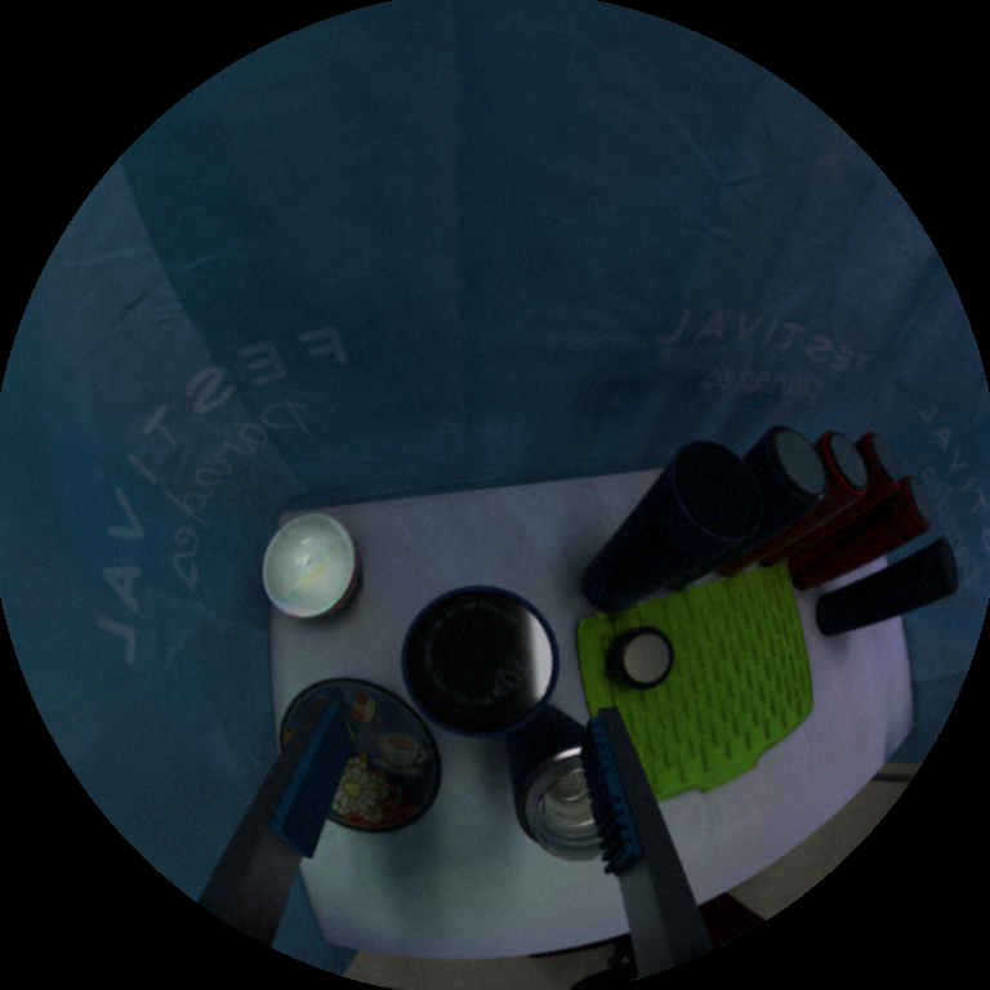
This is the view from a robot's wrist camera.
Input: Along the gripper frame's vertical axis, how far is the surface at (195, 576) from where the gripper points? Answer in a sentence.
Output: The up/down offset of the surface at (195, 576) from the tool axis, in the gripper's own frame, is 2.1 centimetres down.
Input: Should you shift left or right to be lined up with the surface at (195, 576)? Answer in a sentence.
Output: I'd say left.
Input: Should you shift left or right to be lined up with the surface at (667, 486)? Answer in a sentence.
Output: I'd say right.
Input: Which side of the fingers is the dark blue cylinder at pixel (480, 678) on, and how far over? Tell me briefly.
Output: Just about 0.4 centimetres to the right.
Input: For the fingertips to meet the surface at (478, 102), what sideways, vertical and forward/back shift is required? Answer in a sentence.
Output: Travel 0.2 centimetres to the right, 26.2 centimetres up and 6.6 centimetres forward.
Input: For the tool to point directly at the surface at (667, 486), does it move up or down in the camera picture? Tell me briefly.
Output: Up, in its own frame.
